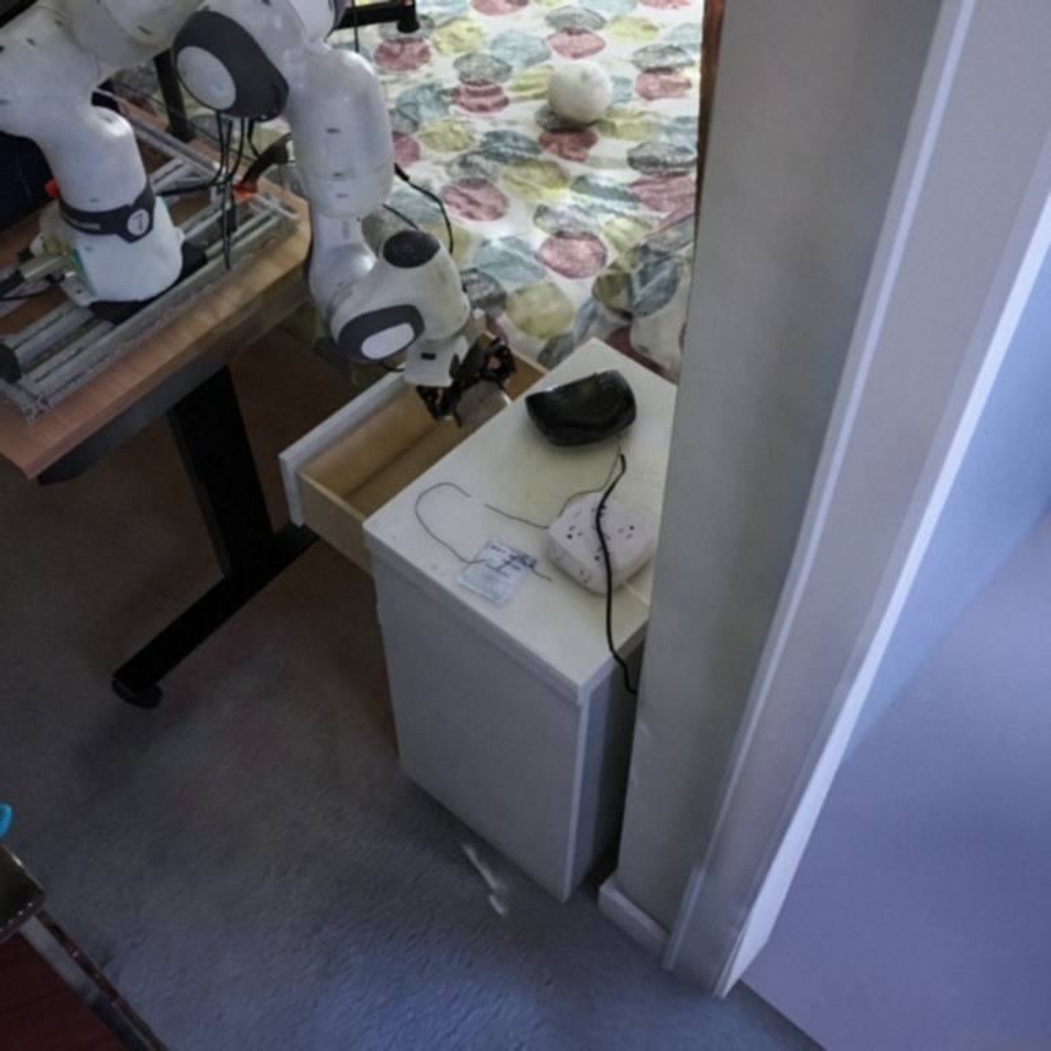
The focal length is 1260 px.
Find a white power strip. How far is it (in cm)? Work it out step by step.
Pixel: (576, 535)
Opposite edges: (546, 545), (600, 543)
Apparent span = √((600 − 546)² + (545 − 543)²) = 54 px
Physical span ≈ 6.7 cm
Depth = focal length × physical span ÷ apparent span = 1260 × 6.7 ÷ 54 = 156.3 cm
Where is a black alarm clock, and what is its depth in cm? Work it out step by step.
Pixel: (593, 400)
Opposite edges: (536, 427), (633, 395)
Apparent span = √((633 − 536)² + (427 − 395)²) = 102 px
Physical span ≈ 13.4 cm
Depth = focal length × physical span ÷ apparent span = 1260 × 13.4 ÷ 102 = 165.5 cm
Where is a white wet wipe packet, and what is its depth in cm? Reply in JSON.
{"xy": [485, 585], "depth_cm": 151.2}
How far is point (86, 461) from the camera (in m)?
1.689
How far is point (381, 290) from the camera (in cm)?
154.5
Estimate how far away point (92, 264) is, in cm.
166.4
